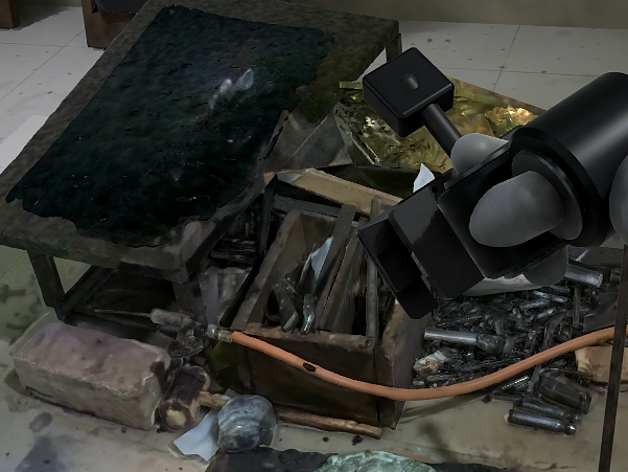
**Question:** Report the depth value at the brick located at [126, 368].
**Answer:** about 152 cm

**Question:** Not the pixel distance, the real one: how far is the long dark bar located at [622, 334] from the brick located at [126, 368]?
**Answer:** about 78 cm

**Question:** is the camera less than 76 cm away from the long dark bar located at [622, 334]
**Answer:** no

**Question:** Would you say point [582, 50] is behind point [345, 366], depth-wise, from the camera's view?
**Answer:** yes

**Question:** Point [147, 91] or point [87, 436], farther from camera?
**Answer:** point [147, 91]

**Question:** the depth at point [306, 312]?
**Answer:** about 143 cm

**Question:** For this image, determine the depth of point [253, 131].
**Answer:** about 171 cm

